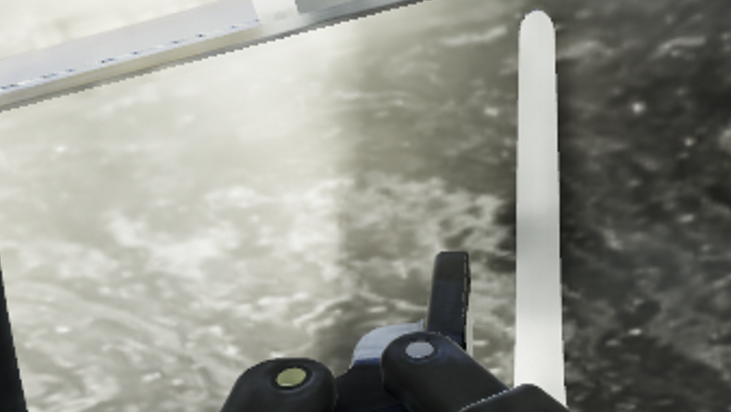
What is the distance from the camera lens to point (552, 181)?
0.533 feet

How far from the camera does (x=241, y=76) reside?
0.557ft

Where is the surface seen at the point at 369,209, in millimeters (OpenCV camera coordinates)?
(2, 1, 176)

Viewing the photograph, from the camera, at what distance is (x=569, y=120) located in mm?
162

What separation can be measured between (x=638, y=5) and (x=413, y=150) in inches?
2.18

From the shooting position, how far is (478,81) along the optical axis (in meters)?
0.162

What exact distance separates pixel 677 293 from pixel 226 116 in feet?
0.354

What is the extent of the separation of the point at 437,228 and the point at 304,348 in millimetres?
45

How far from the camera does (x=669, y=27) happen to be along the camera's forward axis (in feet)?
0.498

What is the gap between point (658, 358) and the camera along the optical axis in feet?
0.585

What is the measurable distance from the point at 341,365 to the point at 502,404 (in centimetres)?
10.0

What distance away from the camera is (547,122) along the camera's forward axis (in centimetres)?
15.9

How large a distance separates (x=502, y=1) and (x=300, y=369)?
0.084 meters

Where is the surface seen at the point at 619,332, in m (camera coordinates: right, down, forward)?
(0.060, 0.030, 0.177)

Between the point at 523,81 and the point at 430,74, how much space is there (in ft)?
0.064

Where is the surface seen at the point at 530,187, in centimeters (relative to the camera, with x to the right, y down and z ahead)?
(3.6, -0.4, 16.4)

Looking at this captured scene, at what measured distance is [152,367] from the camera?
19.9 centimetres

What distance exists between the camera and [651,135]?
0.160m
